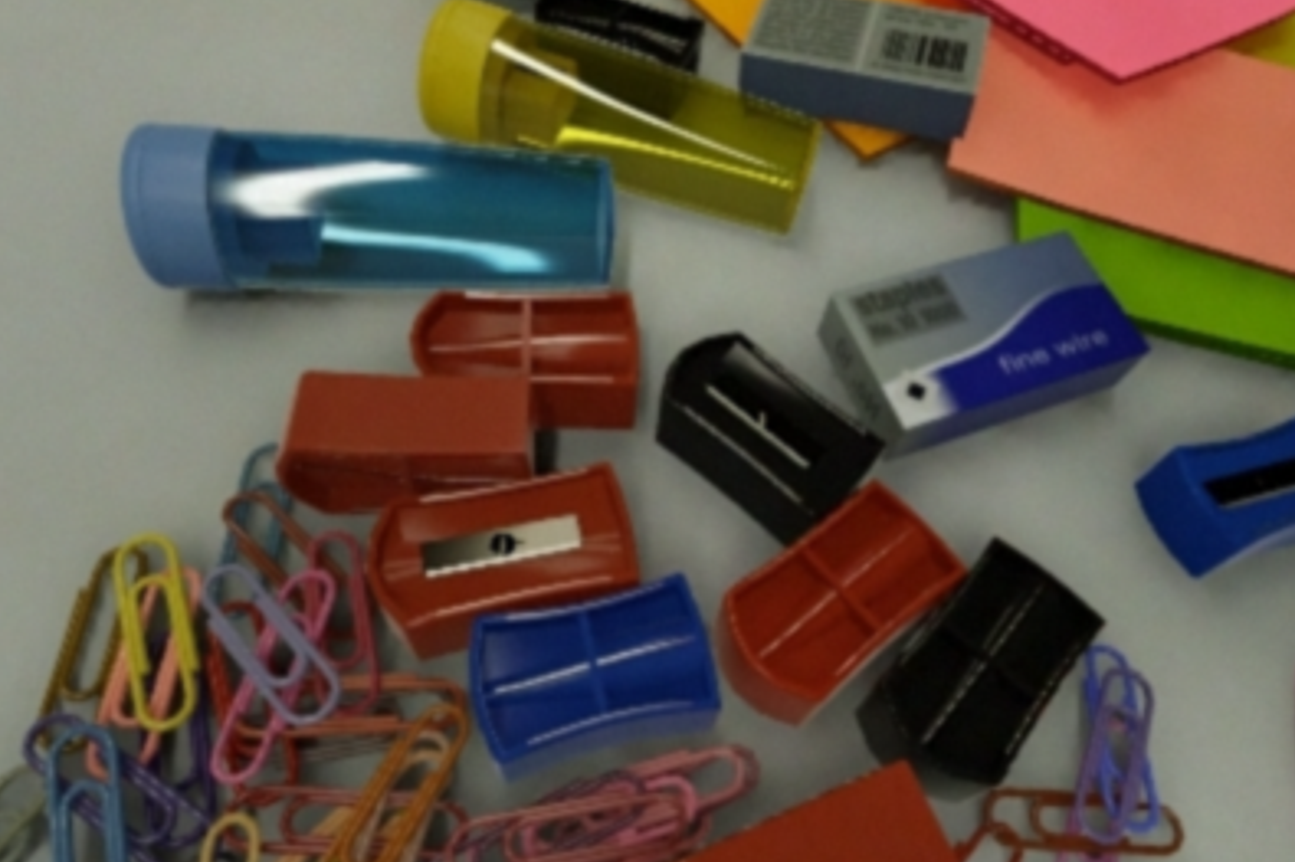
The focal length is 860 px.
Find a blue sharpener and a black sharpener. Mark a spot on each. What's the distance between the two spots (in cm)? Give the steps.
Blue sharpener: at (1181, 506), depth: about 14.4 cm
Black sharpener: at (755, 447), depth: about 13.6 cm
Difference across the image: about 7.2 cm
Depth difference = 14.4 - 13.6 = 0.8 cm
Straight-line distance = sqrt(difference across the image^2 + depth difference^2) = sqrt(7.2^2 + 0.8^2) = 7.2 cm
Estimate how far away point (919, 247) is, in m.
0.182
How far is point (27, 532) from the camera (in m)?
0.126
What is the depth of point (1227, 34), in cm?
21.7
